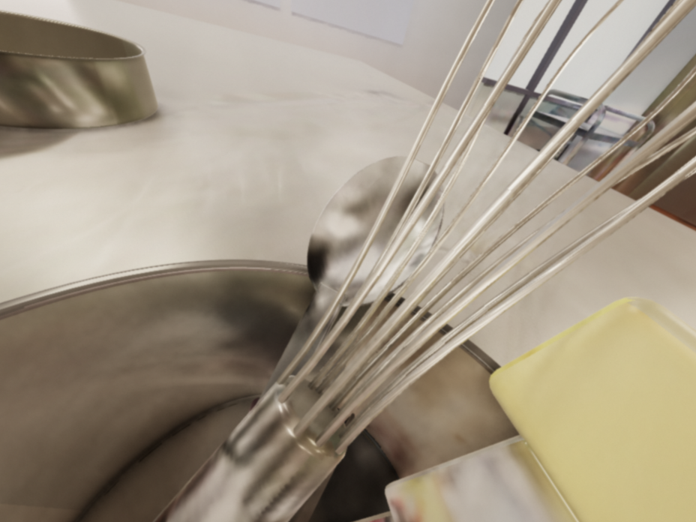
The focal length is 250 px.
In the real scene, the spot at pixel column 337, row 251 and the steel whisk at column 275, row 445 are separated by 5.2 centimetres, point to point.
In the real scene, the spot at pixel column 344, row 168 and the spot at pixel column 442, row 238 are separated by 35.9 centimetres, point to point.
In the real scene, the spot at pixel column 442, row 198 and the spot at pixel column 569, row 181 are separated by 4.1 centimetres, point to point.
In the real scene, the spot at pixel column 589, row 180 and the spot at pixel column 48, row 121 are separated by 110.0 centimetres, point to point.
